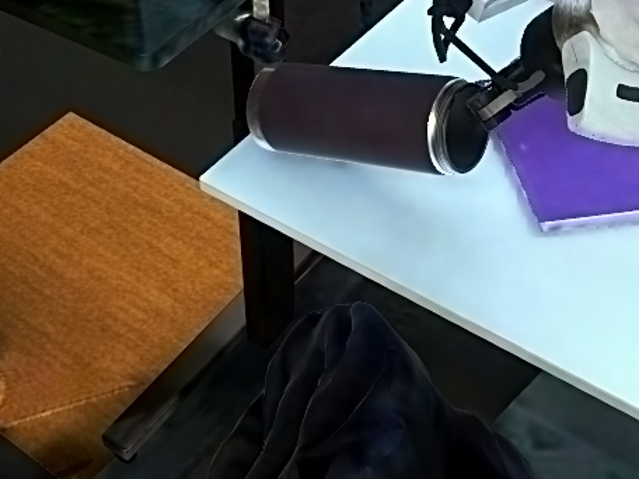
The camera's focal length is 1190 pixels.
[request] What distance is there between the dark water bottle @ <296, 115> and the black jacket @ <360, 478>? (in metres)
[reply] 0.49 m
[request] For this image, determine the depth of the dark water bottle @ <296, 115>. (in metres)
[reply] 1.07 m
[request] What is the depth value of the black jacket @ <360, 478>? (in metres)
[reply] 0.65 m
